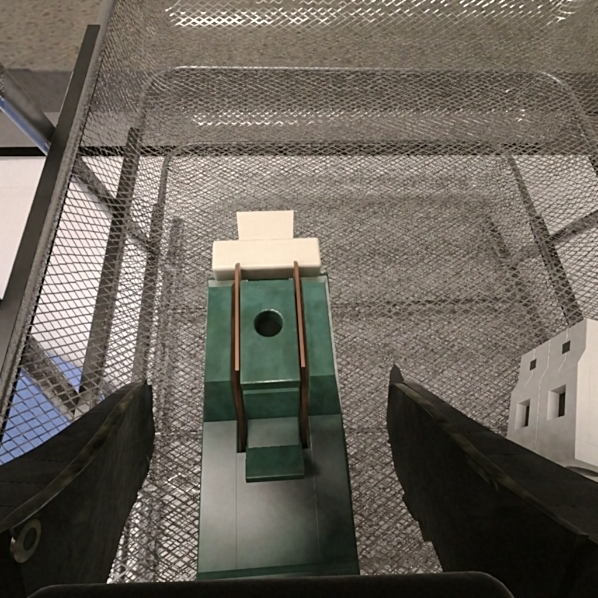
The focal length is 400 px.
<question>how much distance between gripper fingers and the silver mesh rack at (x=56, y=149)
I need it in mm.</question>
<answer>116 mm</answer>
<question>Along the gripper frame's vertical axis, how far is the surface at (x=202, y=4) from where the gripper points, in mm?</question>
<answer>203 mm up</answer>
<question>to point at the surface at (x=16, y=43) how must the gripper move in left right and up down
I need it in mm.</question>
<answer>205 mm left; 159 mm up</answer>
<question>The gripper must shift which way to line up with the surface at (x=202, y=4), left or right?</question>
<answer>Left</answer>
<question>The surface at (x=309, y=239), left or right of the fingertips, and how much, in mm?</question>
<answer>10 mm right</answer>
<question>Would the gripper still be short of the surface at (x=16, y=43) after advancing 200 mm in the direction it points? Reply YES or NO.</question>
<answer>YES</answer>
